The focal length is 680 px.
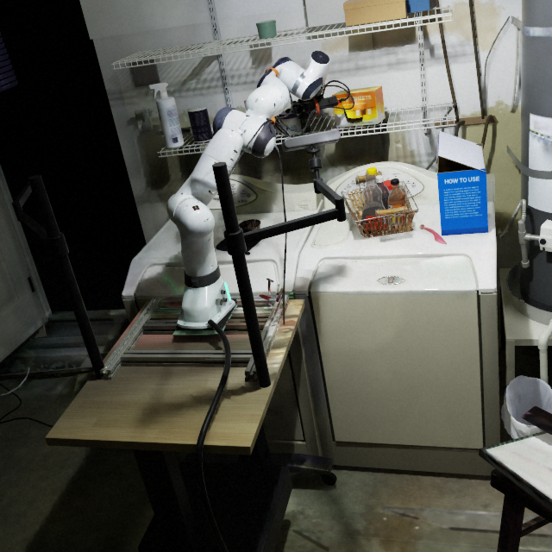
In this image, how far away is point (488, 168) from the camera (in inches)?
117.75

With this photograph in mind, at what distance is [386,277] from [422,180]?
0.57 metres

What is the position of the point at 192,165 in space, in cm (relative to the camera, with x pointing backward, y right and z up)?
(-325.2, -40.0, 53.2)

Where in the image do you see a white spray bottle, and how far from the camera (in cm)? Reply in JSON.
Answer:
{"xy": [174, 131], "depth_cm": 286.0}

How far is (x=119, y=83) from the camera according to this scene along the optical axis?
3.13 meters

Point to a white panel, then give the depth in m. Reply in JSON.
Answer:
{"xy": [365, 310], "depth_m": 2.348}

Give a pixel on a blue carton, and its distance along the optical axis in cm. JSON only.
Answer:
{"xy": [460, 169], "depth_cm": 257.3}

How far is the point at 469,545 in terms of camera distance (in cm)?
233.2

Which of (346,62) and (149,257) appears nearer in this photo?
(149,257)

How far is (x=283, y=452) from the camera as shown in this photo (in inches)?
108.77

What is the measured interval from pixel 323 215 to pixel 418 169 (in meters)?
1.08

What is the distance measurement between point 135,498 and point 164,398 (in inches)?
40.74

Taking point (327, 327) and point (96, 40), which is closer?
point (327, 327)

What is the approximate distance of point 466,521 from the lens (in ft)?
7.96

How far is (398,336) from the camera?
7.754 feet

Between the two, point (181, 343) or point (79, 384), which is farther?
point (79, 384)

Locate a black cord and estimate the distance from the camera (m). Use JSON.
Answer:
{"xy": [199, 466], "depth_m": 1.744}

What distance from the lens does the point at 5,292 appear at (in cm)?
358.2

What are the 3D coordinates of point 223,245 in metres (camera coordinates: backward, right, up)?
(-2.635, -0.203, 0.119)

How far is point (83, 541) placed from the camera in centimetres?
263.0
